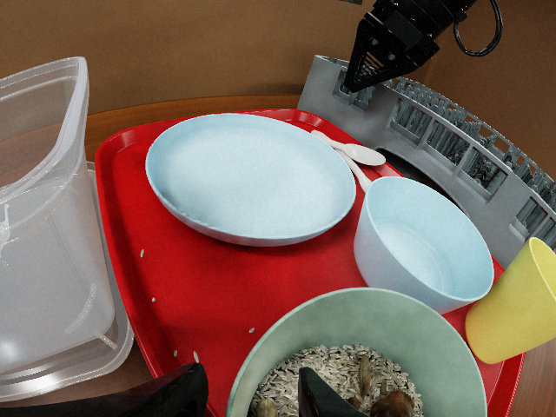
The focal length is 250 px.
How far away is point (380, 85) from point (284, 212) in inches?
8.26

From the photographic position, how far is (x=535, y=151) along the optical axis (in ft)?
1.557

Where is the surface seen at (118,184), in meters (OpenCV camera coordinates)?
(-0.136, -0.020, 0.185)

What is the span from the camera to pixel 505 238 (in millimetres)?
191

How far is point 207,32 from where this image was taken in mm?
304

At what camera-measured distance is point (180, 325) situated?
0.120m

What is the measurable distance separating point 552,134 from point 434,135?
0.647 m

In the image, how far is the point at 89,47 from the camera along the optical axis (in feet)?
0.712

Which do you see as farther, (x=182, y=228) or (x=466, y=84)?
(x=466, y=84)

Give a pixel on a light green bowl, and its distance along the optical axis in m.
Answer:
(419, 329), 0.107 m

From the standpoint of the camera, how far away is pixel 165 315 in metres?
0.121

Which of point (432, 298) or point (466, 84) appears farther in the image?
point (466, 84)

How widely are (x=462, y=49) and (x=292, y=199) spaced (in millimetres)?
213

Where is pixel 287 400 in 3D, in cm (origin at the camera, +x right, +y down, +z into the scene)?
(0.5, 8.6, 9.1)

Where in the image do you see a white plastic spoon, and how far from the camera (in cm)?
(371,155), 29.8 cm

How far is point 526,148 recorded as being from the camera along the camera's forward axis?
501 millimetres

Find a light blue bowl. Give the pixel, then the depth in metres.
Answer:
(430, 257), 0.198 metres

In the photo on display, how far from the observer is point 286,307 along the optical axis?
0.143 m

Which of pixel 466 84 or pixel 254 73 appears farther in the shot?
pixel 466 84

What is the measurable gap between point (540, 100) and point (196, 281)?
963mm

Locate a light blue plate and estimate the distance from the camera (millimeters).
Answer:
(271, 172), 237 millimeters
